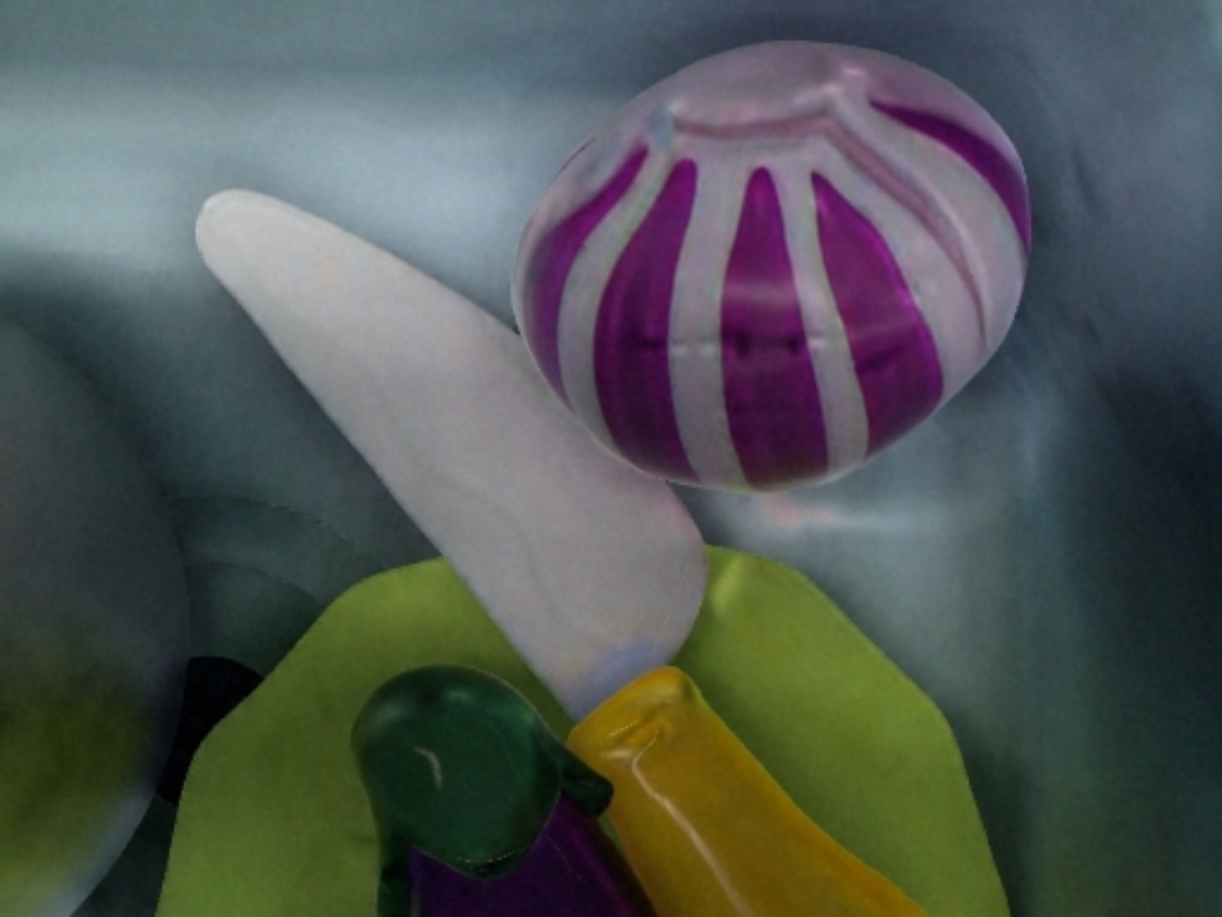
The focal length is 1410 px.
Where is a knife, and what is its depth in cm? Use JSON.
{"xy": [581, 548], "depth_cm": 16.7}
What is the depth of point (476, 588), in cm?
16.5
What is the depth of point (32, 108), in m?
0.172
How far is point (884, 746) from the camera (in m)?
0.172
